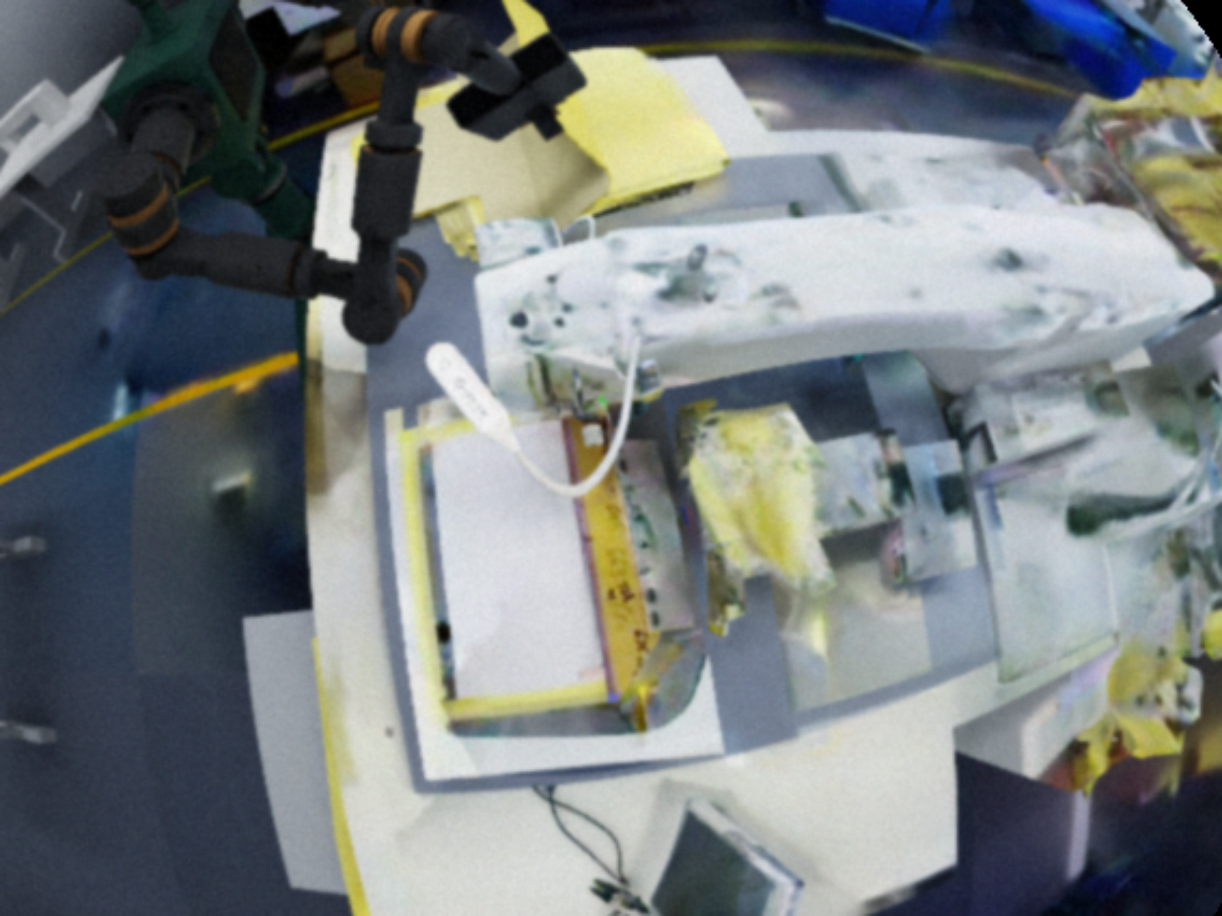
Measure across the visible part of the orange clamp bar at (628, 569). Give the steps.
True size ≈ 10.9 cm
Edge pixels: (590, 576), (682, 560)
Size in the image = √((682 − 590)² + (576 − 560)²) = 93 px
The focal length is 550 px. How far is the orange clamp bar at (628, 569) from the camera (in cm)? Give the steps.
Distance = focal length × true size ÷ size in the image = 550 × 10.9 ÷ 93 = 64.5 cm
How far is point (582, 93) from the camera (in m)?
0.834
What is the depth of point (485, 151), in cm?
81.6
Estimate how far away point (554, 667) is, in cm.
63.6
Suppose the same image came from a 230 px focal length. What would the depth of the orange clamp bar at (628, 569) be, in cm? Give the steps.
Distance = focal length × true size ÷ size in the image = 230 × 10.9 ÷ 93 = 27.0 cm
